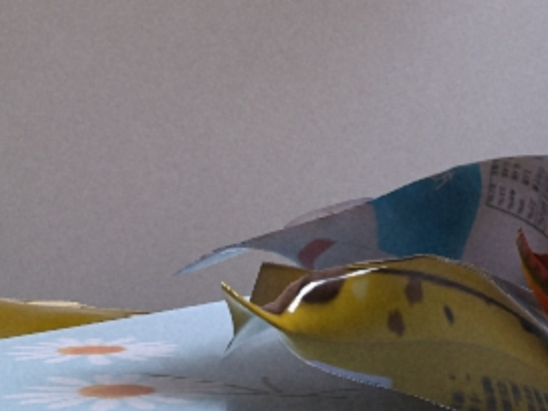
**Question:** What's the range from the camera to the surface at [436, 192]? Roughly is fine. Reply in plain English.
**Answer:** In camera coordinates, the surface at [436, 192] has a depth of 24 in.

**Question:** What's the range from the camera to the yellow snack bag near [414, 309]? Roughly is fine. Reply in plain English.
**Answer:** In camera coordinates, the yellow snack bag near [414, 309] has a depth of 20 in.

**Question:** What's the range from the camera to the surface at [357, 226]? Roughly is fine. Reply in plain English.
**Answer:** In camera coordinates, the surface at [357, 226] has a depth of 23 in.

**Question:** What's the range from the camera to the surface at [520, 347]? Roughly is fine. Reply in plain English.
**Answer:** In camera coordinates, the surface at [520, 347] has a depth of 20 in.

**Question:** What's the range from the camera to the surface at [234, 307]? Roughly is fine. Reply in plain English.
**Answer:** In camera coordinates, the surface at [234, 307] has a depth of 20 in.

